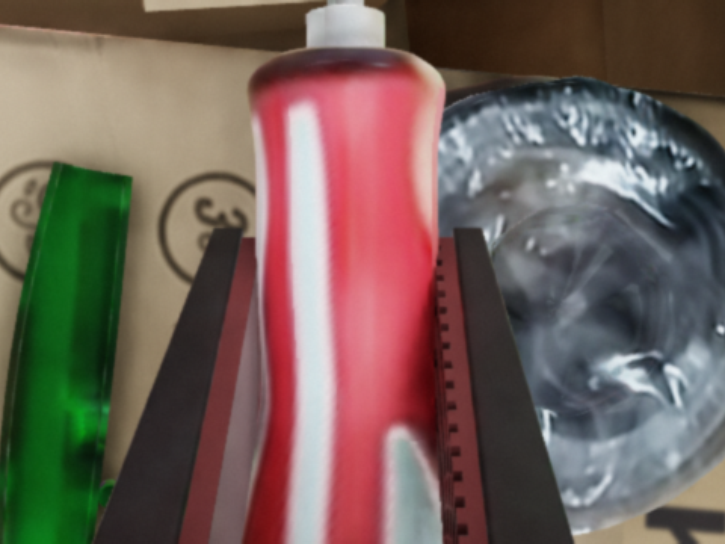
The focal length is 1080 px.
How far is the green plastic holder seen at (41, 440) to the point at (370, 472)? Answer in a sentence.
The distance is about 18.3 centimeters.
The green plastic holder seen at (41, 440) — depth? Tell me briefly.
30.6 centimeters from the camera.
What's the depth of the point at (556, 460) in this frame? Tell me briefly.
Maybe 29.8 centimeters.
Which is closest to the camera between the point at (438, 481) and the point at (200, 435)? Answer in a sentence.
It looks like the point at (200, 435) is nearer.
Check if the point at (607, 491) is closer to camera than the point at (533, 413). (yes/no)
no
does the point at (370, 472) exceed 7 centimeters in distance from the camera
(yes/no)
yes
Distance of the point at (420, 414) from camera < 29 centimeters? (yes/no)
yes
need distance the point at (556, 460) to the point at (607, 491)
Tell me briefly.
About 1.9 centimeters, straight-line.
